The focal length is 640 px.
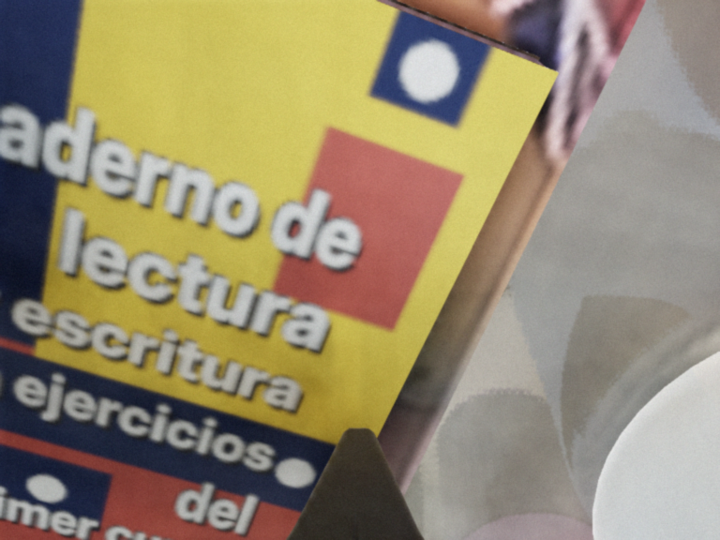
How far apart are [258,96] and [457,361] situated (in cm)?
6.6

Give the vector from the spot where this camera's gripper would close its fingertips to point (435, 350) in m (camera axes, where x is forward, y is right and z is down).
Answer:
(0.016, 0.015, -0.016)

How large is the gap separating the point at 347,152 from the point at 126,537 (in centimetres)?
9.8

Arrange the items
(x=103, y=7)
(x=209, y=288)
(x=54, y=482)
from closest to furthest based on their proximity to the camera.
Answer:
(x=103, y=7)
(x=209, y=288)
(x=54, y=482)

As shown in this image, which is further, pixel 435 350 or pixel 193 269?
pixel 435 350

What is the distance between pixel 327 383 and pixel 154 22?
6.5 centimetres

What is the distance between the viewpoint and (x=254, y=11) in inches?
3.37

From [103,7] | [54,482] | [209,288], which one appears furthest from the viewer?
[54,482]

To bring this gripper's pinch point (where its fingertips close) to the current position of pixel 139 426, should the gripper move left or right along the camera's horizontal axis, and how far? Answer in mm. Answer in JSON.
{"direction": "left", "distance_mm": 42}

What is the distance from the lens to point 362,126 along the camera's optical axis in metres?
0.09

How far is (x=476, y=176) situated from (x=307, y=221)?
0.088 feet

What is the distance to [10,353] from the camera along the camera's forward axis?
0.374ft

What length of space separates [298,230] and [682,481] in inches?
5.50

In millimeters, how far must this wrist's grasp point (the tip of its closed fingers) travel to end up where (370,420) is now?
10

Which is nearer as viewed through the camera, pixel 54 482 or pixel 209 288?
pixel 209 288

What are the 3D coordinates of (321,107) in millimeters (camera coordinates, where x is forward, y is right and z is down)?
(91, -6, -23)

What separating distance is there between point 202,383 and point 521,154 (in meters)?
0.07

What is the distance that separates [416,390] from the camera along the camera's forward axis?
0.13m

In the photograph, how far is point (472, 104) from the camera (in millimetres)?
90

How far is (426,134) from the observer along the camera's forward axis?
0.304 feet

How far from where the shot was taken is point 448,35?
86 mm

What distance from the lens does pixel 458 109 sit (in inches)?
3.57

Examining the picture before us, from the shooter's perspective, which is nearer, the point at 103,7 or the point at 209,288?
the point at 103,7

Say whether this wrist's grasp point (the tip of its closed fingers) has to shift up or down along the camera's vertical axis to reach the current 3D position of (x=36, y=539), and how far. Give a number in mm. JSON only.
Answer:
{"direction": "down", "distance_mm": 26}

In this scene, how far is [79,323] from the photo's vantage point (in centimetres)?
11.0

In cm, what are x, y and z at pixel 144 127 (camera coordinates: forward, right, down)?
(9.4, -3.2, -2.1)

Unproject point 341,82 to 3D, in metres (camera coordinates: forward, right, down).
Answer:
(0.090, -0.003, -0.026)
